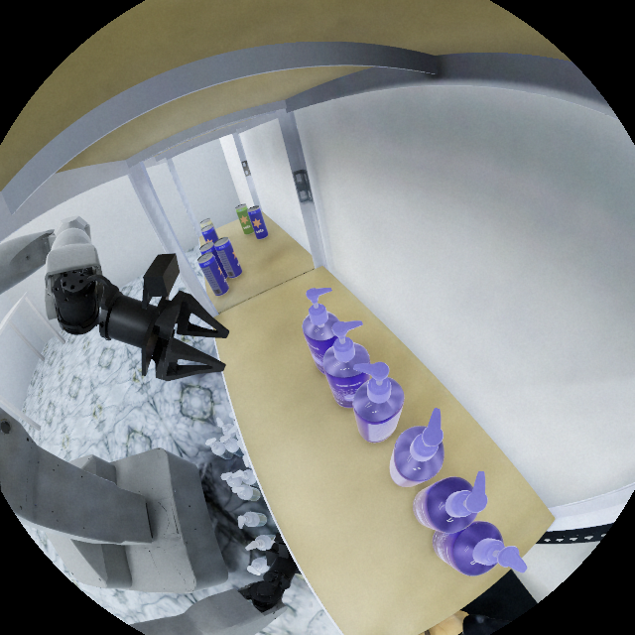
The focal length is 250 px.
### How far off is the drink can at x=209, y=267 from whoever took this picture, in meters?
0.708

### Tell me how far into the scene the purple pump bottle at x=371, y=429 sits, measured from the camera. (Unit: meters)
0.322

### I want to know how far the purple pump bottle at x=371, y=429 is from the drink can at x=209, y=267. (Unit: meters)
0.643

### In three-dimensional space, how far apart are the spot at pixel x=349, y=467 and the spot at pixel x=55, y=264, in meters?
0.554

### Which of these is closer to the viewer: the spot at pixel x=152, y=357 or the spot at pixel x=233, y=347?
spot at pixel x=152, y=357

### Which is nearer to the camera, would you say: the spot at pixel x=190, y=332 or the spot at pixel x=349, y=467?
spot at pixel x=190, y=332

